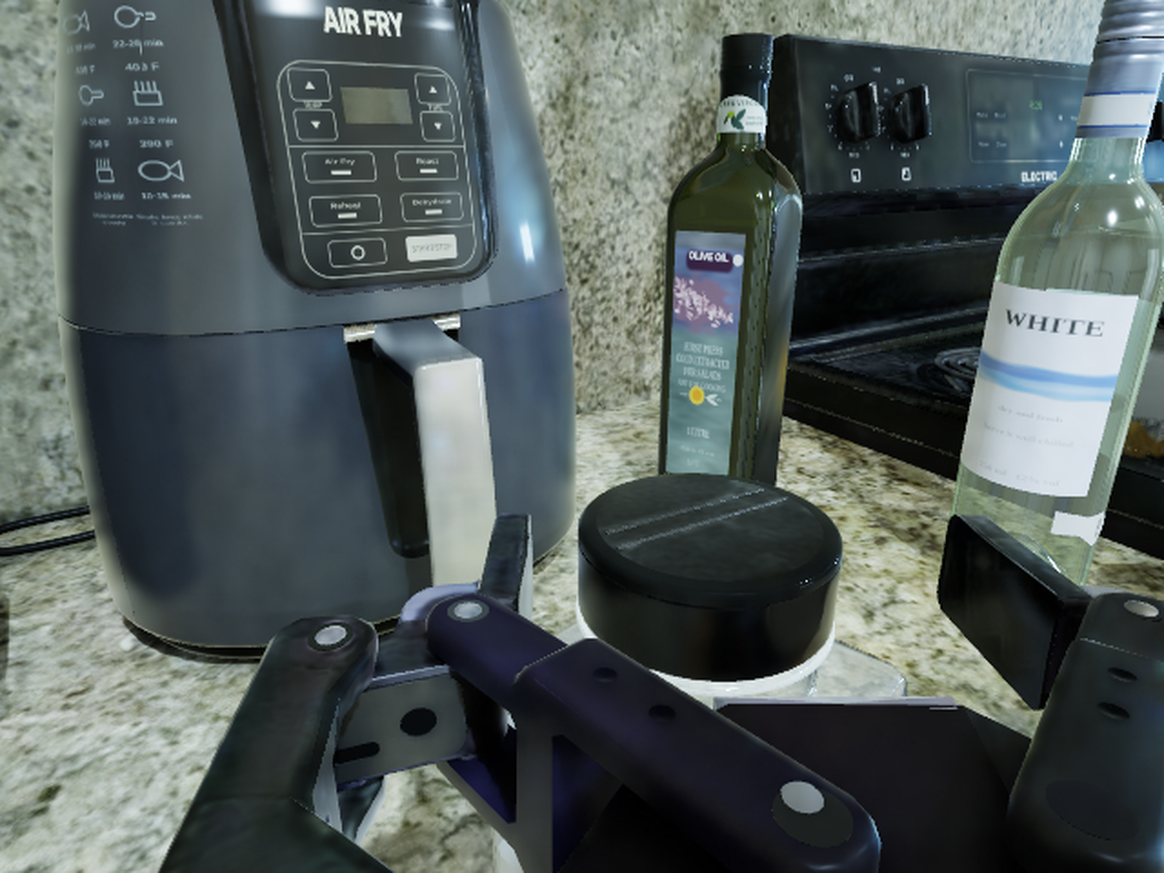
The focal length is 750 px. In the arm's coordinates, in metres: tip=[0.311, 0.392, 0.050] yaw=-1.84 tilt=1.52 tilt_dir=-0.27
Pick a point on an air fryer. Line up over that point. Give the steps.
Air fryer: at (393, 139)
Going straight down, the gripper lands at: (704, 810)
Gap right in the picture ≈ -0.108 m
Gap up in the picture ≈ 0.182 m
Picture right, in the arm's axes = (cos(yaw), sin(yaw)) = (cos(-1.84), sin(-1.84)) = (-0.266, -0.964)
Picture up, in the arm's axes = (-sin(yaw), cos(yaw)) = (0.964, -0.266)
Move = gap right · picture right + gap up · picture up = -0.108 · (-0.266, -0.964) + 0.182 · (0.964, -0.266) = (0.204, 0.056) m
New position = tip + move = (0.311, 0.392) + (0.204, 0.056) = (0.515, 0.448) m
Distance to move = √(0.204² + 0.056²) = 0.212 m
Lined up to begin with (within 0.02 m)? 0.212 ≥ 0.02, so no
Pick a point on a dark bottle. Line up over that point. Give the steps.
Dark bottle: at (722, 413)
Going straight down, the gripper lands at: (704, 810)
Gap right in the picture ≈ 0.064 m
Gap up in the picture ≈ 0.324 m
Picture right, in the arm's axes = (cos(yaw), sin(yaw)) = (cos(-1.84), sin(-1.84)) = (-0.266, -0.964)
Picture up, in the arm's axes = (-sin(yaw), cos(yaw)) = (0.964, -0.266)
Move = gap right · picture right + gap up · picture up = 0.064 · (-0.266, -0.964) + 0.324 · (0.964, -0.266) = (0.295, -0.148) m
New position = tip + move = (0.311, 0.392) + (0.295, -0.148) = (0.606, 0.244) m
Distance to move = √(0.295² + (-0.148)²) = 0.330 m
Lined up to begin with (within 0.02 m)? 0.330 ≥ 0.02, so no
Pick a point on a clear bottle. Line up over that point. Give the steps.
Clear bottle: at (1037, 337)
Going straight down, the gripper lands at: (704, 810)
Gap right in the picture ≈ 0.198 m
Gap up in the picture ≈ 0.216 m
Picture right, in the arm's axes = (cos(yaw), sin(yaw)) = (cos(-1.84), sin(-1.84)) = (-0.266, -0.964)
Picture up, in the arm's axes = (-sin(yaw), cos(yaw)) = (0.964, -0.266)
Move = gap right · picture right + gap up · picture up = 0.198 · (-0.266, -0.964) + 0.216 · (0.964, -0.266) = (0.156, -0.248) m
New position = tip + move = (0.311, 0.392) + (0.156, -0.248) = (0.467, 0.144) m
Distance to move = √(0.156² + (-0.248)²) = 0.293 m
Lined up to begin with (within 0.02 m)? 0.293 ≥ 0.02, so no
